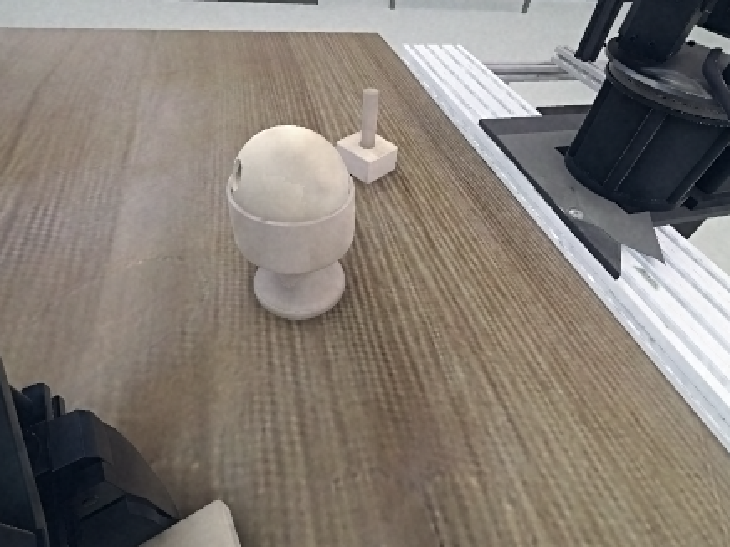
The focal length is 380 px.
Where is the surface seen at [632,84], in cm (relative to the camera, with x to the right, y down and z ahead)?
(16.1, -11.4, 21.9)

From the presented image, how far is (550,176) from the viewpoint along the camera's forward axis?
0.276 metres

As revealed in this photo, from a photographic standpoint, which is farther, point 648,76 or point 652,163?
point 652,163

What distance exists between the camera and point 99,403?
145mm

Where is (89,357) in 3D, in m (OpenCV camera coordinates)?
(-0.107, 0.032, 0.156)

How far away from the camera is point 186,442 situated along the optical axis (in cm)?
13.8

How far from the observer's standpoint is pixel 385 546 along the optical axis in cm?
12.0

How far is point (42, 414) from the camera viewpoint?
0.265ft

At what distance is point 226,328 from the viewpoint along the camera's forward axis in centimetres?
16.8

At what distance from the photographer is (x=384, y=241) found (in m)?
0.211

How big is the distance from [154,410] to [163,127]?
208mm

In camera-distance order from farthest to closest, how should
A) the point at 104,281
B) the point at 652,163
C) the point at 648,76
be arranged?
the point at 652,163 > the point at 648,76 > the point at 104,281

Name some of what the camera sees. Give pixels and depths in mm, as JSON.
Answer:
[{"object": "wooden cube", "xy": [349, 148], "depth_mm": 239}, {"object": "wooden egg cup", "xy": [293, 256], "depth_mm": 139}, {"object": "thin wooden cylinder", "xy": [370, 119], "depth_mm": 227}, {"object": "wooden ball", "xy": [263, 174], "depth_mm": 124}]

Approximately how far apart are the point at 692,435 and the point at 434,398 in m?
0.104

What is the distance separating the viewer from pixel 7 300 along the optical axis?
17.2 cm

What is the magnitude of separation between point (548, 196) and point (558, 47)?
38.0 cm

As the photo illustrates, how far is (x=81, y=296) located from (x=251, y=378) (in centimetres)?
8.8
